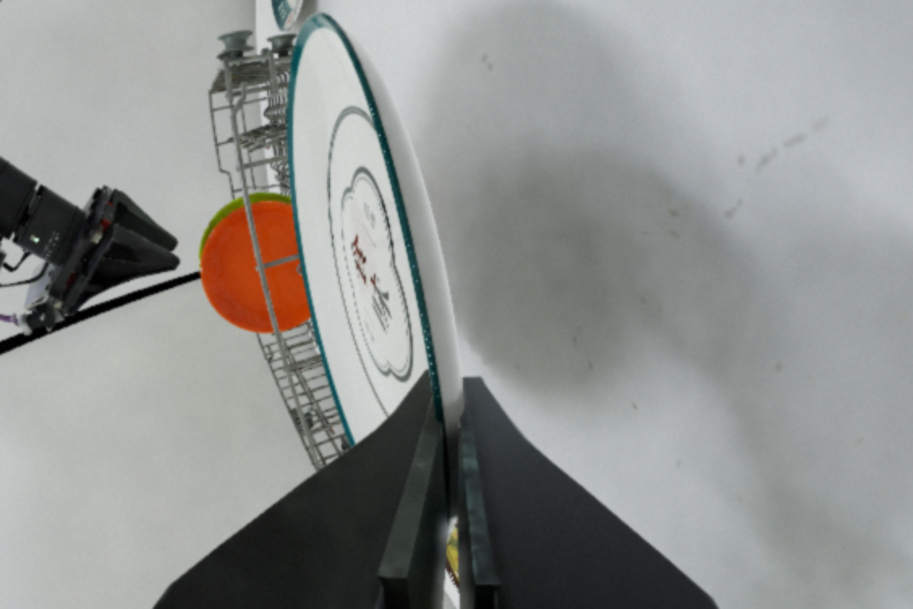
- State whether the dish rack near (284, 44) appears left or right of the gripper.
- left
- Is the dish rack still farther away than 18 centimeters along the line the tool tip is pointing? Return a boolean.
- true
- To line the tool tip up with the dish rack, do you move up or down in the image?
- up
